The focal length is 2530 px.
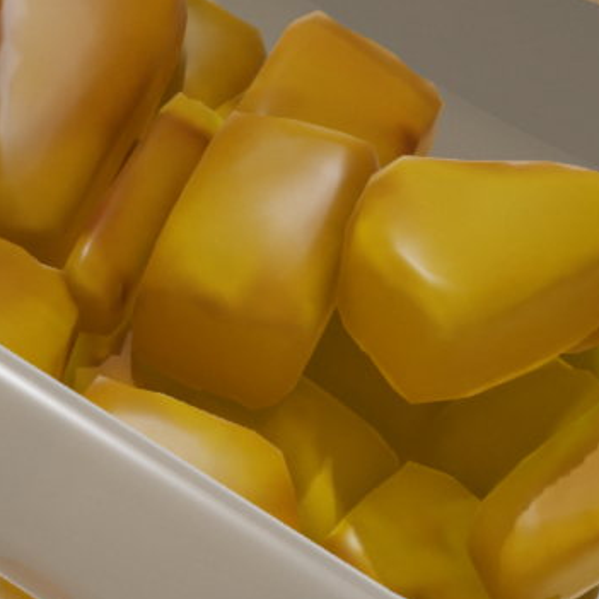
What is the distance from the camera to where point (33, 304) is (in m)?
0.304

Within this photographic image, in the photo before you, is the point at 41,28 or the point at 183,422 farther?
the point at 41,28

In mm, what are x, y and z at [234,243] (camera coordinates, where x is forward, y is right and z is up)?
(302, -8, 7)

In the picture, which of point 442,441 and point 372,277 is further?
point 442,441

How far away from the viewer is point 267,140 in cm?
31.2

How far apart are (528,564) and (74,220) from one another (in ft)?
0.241

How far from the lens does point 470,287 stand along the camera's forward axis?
0.287 m

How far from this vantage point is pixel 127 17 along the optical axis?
33.4 cm

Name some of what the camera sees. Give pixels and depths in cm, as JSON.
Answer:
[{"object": "diced mango", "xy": [545, 253], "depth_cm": 29.4}]

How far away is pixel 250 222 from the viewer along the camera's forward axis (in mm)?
304

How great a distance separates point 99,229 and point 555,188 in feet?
0.185

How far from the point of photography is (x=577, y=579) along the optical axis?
0.994 ft

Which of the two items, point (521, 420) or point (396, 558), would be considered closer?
point (396, 558)

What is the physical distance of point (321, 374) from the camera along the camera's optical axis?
319 mm

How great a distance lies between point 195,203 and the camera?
0.307 metres

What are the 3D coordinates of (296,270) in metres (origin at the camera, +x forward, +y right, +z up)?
(0.300, 0.000, 0.003)

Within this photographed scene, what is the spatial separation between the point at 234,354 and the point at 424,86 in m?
0.056
